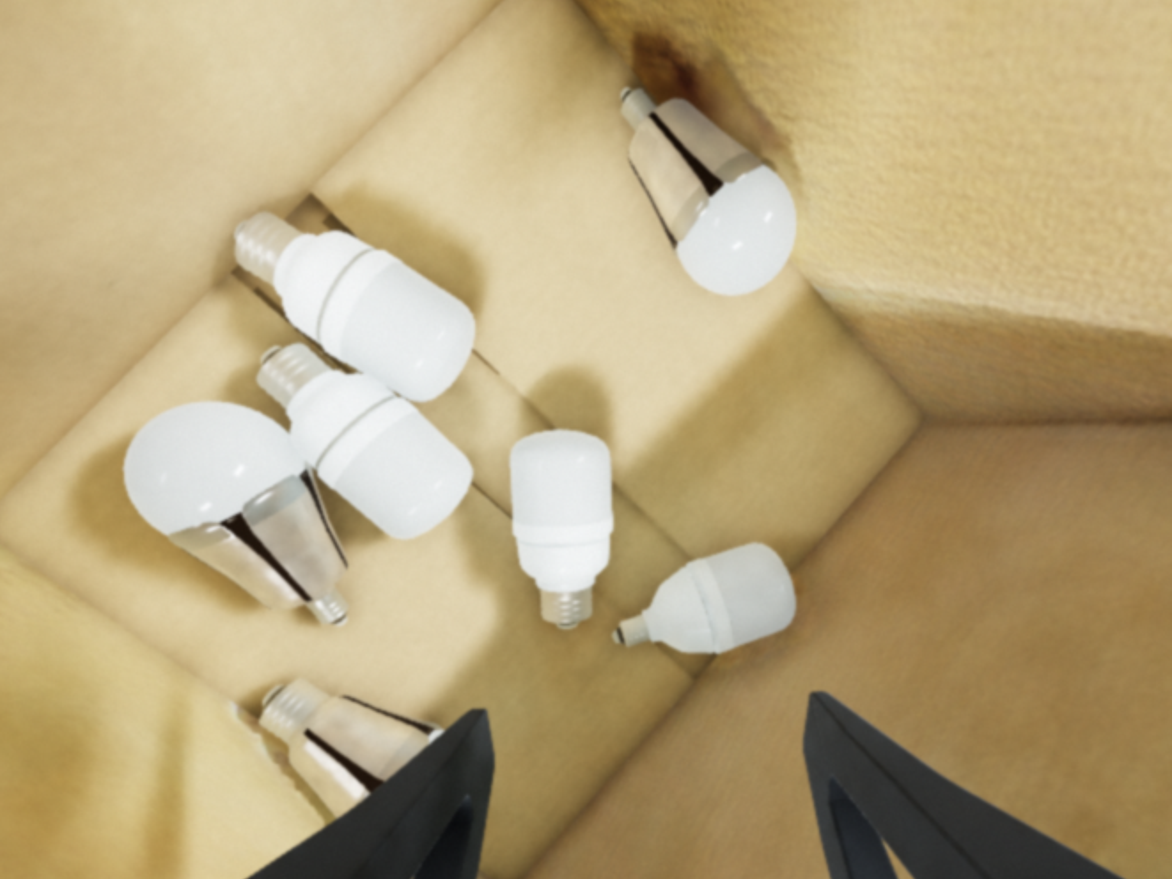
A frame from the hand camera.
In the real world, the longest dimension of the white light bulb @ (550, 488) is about 3.8 inches.
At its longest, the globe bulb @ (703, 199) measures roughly 3.5 inches.
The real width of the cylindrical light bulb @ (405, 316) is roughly 1.8 inches.
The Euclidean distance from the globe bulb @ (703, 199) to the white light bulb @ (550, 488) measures 5.7 inches.
